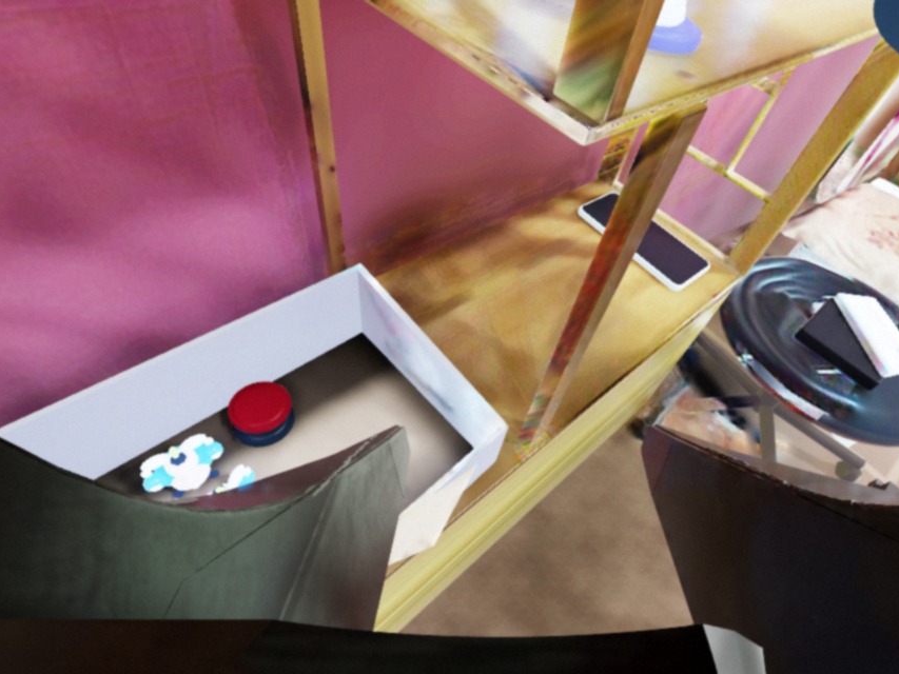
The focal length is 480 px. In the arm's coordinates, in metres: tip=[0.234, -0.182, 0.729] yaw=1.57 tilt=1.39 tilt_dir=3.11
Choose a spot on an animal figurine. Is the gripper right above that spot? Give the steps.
Animal figurine: pixel (196, 454)
Spot straight below the gripper: (421, 666)
Offset right in the picture ≈ -0.182 m
Offset up in the picture ≈ 0.083 m
Picture right, in the arm's axes = (cos(yaw), sin(yaw)) = (cos(1.57), sin(1.57)) = (0.001, 1.000)
Picture up, in the arm's axes = (-sin(yaw), cos(yaw)) = (-1.000, 0.001)
Move = offset right × picture right + offset up × picture up = -0.182 × (0.001, 1.000) + 0.083 × (-1.000, 0.001) = (-0.083, -0.182) m
New position = tip + move = (0.234, -0.182) + (-0.083, -0.182) = (0.151, -0.364) m
Distance to move = √((-0.083)² + (-0.182)²) = 0.200 m
Lined up (within 0.02 m)? 0.200 ≥ 0.02, so no
